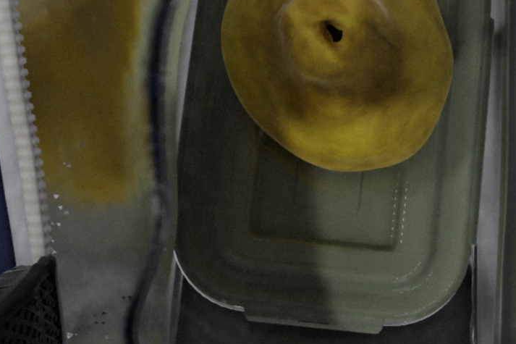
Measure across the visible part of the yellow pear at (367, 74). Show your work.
Physical size ≈ 6.8 cm
Endpoints: (227, 74), (452, 74)
Apparent size = 452 - 227 = 225 px
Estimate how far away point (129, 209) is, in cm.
22.9
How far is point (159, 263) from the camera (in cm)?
24.8
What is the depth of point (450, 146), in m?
0.289
